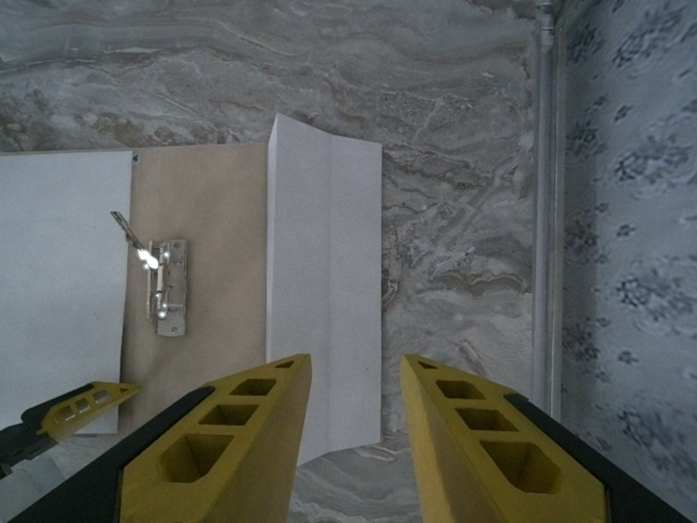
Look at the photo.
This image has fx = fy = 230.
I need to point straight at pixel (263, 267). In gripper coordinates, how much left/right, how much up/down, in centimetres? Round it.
Left: 10 cm; down: 2 cm.
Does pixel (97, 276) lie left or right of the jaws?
Left.
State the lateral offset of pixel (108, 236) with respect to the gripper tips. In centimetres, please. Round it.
Left: 27 cm.
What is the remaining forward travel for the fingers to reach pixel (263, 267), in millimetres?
143 mm.
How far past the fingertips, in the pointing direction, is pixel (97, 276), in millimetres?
138 mm.
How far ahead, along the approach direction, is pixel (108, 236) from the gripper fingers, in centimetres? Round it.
16 cm.
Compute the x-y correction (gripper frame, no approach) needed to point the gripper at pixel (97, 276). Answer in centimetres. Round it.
Left: 28 cm; down: 3 cm.
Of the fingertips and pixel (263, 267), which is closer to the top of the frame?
Pixel (263, 267).
